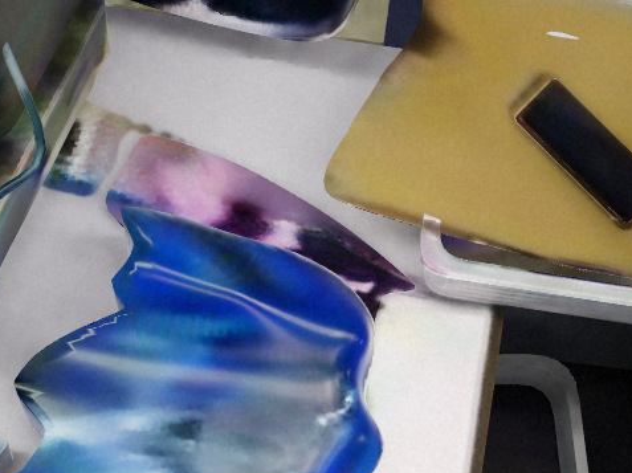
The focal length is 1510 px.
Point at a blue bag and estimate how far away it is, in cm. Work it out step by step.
Position in the image: (211, 329)
Endpoints: (22, 368), (371, 368)
Size in pixels = 371 - 22 = 349 px
Real size ≈ 35.4 cm
Distance = focal length · real size / size in pixels = 1510 · 35.4 / 349 = 153.2 cm
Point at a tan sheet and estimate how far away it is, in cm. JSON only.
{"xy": [395, 143], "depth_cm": 158.3}
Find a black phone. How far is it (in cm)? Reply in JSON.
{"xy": [612, 178], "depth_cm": 162.3}
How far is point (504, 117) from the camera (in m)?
1.608
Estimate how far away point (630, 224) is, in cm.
161.4
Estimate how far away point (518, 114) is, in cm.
160.9
